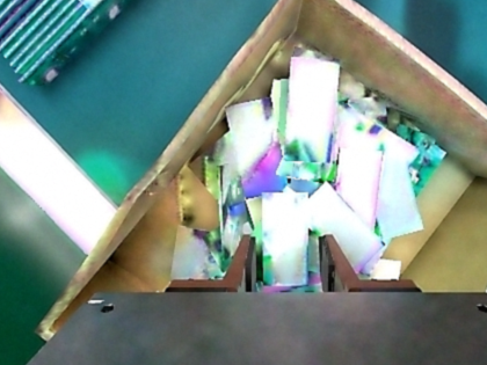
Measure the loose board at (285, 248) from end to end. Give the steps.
Real size: about 5.7 cm
Opposite edges: (285, 192), (285, 286)
Apparent size = 286 - 192 = 94 px
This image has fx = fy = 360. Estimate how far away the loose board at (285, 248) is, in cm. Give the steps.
Depth = focal length * real size / apparent size = 360 * 5.7 / 94 = 21.8 cm
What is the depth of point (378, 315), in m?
0.11
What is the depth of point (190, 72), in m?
0.24
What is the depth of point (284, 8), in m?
0.16
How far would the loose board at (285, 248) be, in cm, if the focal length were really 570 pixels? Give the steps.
Depth = focal length * real size / apparent size = 570 * 5.7 / 94 = 34.6 cm
